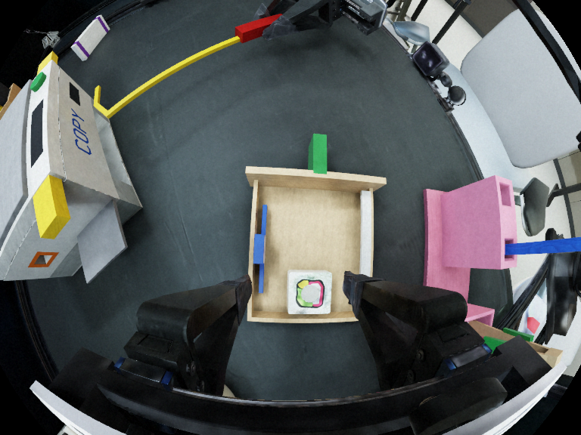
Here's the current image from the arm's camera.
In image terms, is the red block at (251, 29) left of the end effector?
yes
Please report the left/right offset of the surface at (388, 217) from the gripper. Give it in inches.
4.0 inches right or so.
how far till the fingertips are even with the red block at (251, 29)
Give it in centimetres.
9.5 centimetres in the pointing direction.
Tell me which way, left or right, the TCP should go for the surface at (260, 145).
Easy: left.
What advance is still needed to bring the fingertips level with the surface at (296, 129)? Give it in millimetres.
128 millimetres.
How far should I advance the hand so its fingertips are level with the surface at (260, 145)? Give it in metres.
Something like 0.117 metres.
